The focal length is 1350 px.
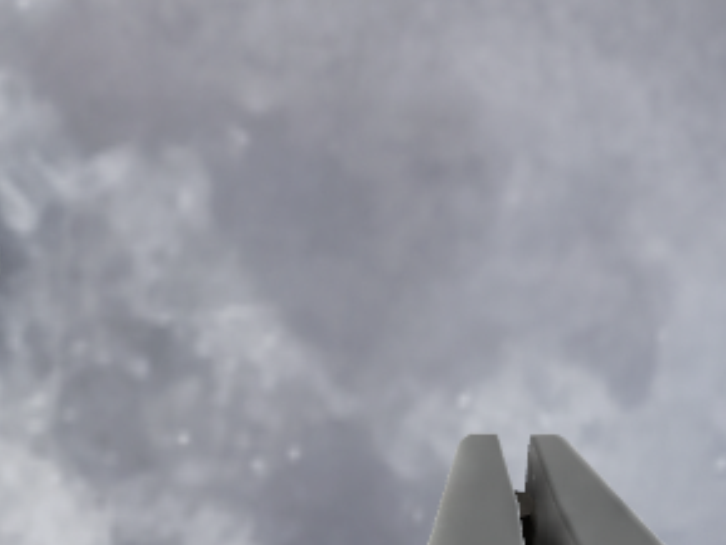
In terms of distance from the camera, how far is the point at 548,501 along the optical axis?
0.359 feet

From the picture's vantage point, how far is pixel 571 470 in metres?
0.11

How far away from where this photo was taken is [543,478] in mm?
113

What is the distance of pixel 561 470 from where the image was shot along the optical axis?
4.42 inches

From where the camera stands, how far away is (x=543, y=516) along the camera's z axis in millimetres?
113

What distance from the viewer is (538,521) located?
0.381 feet

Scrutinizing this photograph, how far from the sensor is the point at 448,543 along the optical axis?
0.321 feet

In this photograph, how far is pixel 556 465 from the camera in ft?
0.37

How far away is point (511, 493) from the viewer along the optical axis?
107 millimetres
